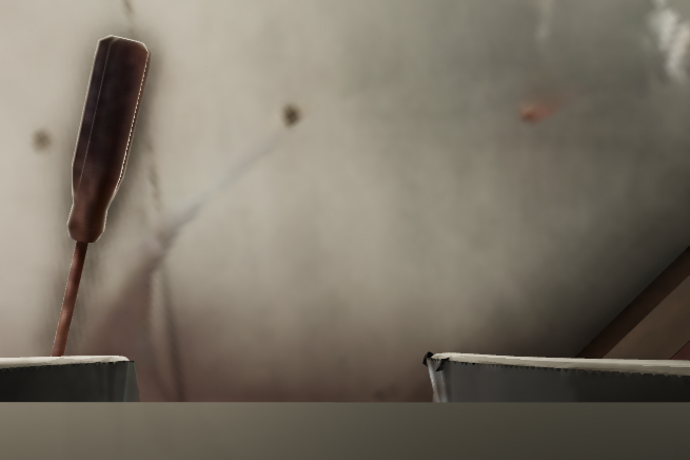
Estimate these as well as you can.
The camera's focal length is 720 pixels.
left-right and up-down from the tool axis to the thin dark handled screwdriver at [112, 54] = left 0.044 metres, up 0.051 metres
point [663, 291] lateral side relative to the gripper = right
fingertip distance (point [588, 346]) = 0.132 metres
fingertip distance (point [688, 353]) = 0.067 metres
remaining TCP advance to the thin dark handled screwdriver at [112, 54] = 0.089 metres
sensor-to-point [663, 291] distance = 0.189 metres
